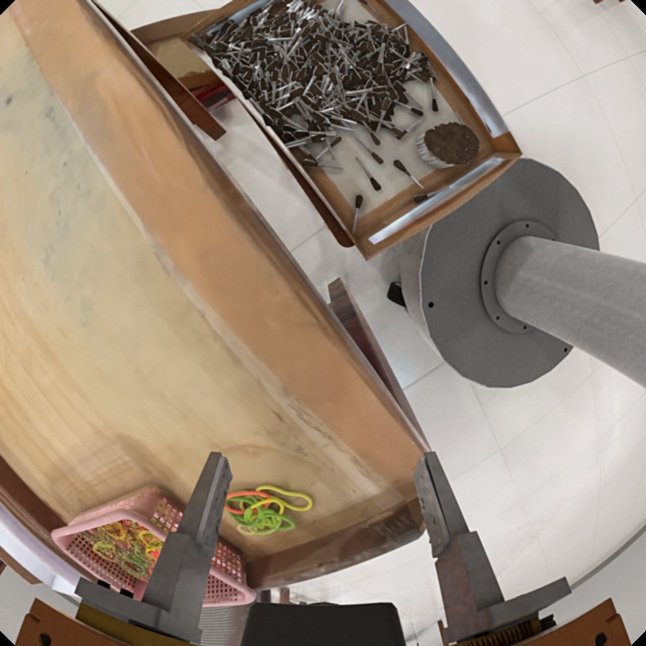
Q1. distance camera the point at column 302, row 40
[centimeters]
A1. 23.2 centimeters.

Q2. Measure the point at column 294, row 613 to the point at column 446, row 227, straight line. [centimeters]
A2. 60.5 centimeters.

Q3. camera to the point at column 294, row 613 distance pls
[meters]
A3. 0.031 meters.

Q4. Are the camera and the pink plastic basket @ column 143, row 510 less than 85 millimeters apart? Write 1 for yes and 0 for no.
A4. 0

